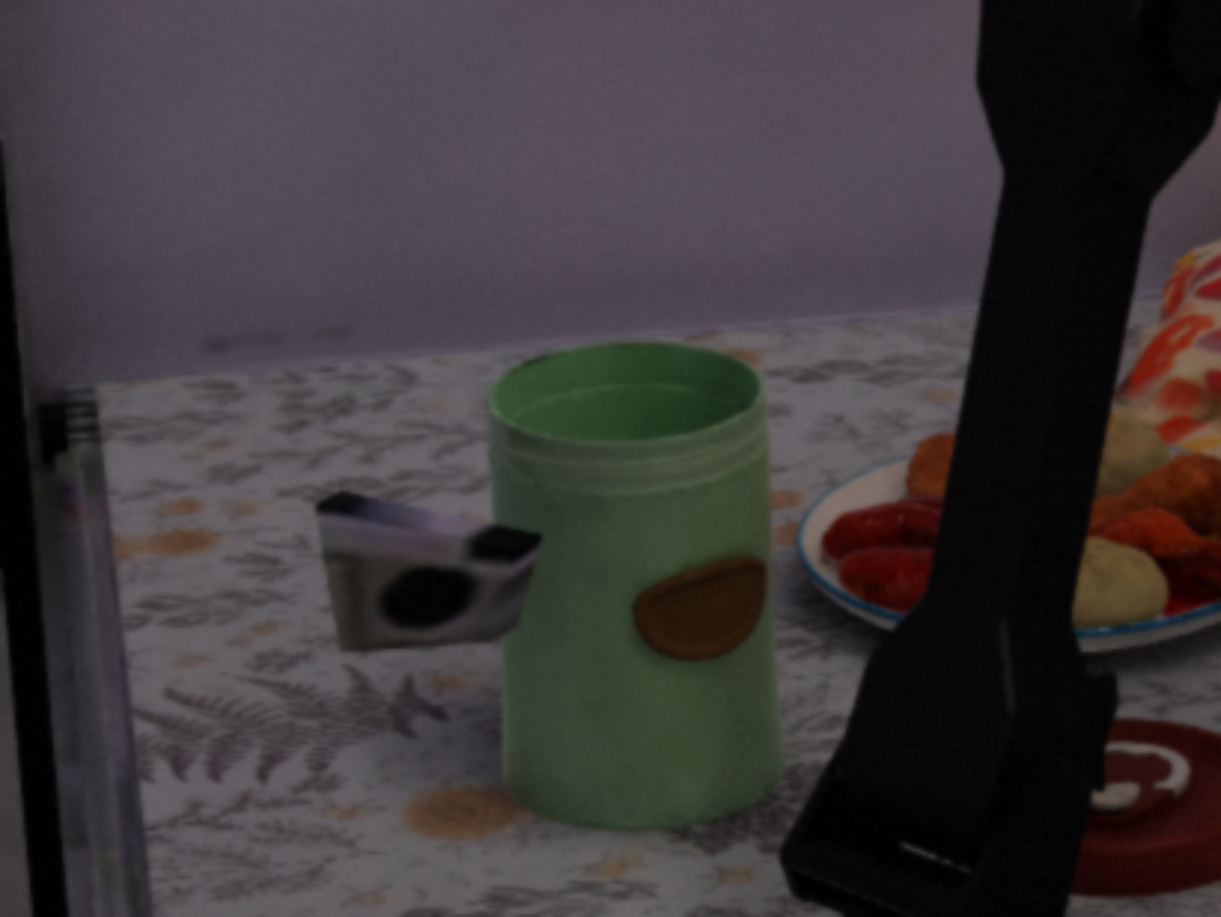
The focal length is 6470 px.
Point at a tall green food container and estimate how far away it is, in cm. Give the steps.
Position in the image: (629, 593)
Edge pixels: (623, 342), (647, 830)
Size in the image = sqrt((647 - 623)**2 + (830 - 342)**2) = 489 px
Actual size ~ 18.8 cm
Depth = focal length * actual size / size in the image = 6470 * 18.8 / 489 = 248.7 cm
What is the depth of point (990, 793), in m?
2.142
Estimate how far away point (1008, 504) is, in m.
2.147
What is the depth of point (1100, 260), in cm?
213.7
